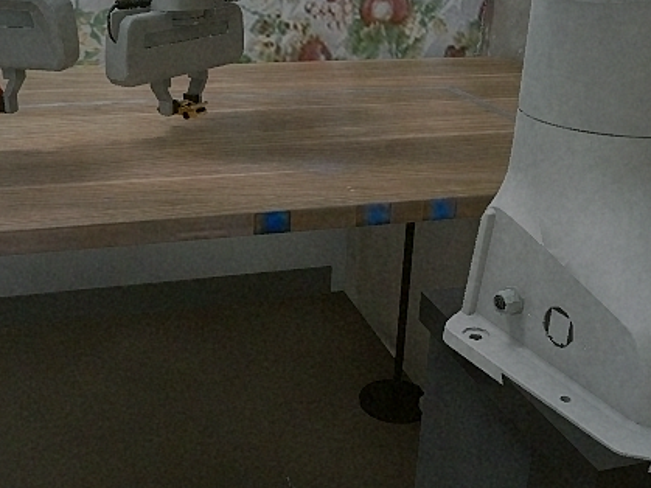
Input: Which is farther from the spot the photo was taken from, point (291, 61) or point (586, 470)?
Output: point (291, 61)
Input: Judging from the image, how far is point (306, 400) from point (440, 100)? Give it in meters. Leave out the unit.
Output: 1.01
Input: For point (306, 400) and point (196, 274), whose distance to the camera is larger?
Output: point (196, 274)
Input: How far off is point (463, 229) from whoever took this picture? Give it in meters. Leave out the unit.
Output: 1.79
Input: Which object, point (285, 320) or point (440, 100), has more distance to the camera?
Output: point (285, 320)
